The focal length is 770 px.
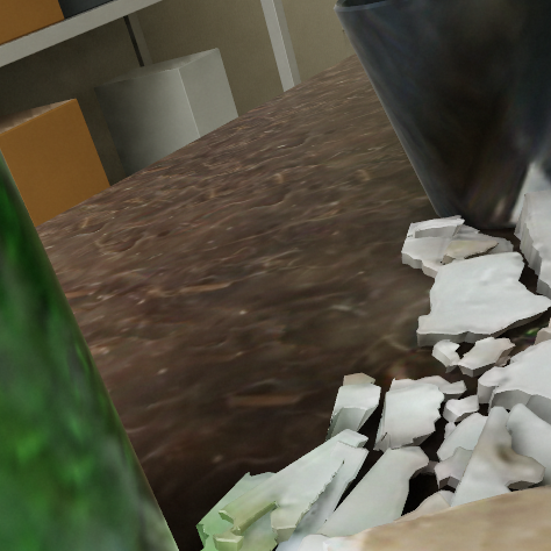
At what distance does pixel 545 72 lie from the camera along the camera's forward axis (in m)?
0.215

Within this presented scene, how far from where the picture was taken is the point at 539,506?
0.098 m

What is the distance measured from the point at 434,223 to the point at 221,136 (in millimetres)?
284

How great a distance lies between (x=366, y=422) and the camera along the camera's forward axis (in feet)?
0.567

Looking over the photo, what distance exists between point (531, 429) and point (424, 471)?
0.069 ft

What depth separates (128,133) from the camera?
171.5cm

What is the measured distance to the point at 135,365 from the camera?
23.3 centimetres

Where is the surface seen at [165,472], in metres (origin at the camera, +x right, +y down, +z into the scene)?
(-0.026, 0.047, 0.175)

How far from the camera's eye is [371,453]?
0.162 m

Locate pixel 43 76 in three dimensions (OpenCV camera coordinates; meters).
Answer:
(-0.500, -0.420, 1.683)

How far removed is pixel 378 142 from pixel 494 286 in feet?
0.631

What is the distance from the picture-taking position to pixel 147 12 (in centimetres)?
193.1

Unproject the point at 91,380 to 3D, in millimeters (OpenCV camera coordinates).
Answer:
(-24, 14, 99)

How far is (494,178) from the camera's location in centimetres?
23.6

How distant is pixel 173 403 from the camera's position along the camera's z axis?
0.671ft

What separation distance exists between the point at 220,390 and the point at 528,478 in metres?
0.099
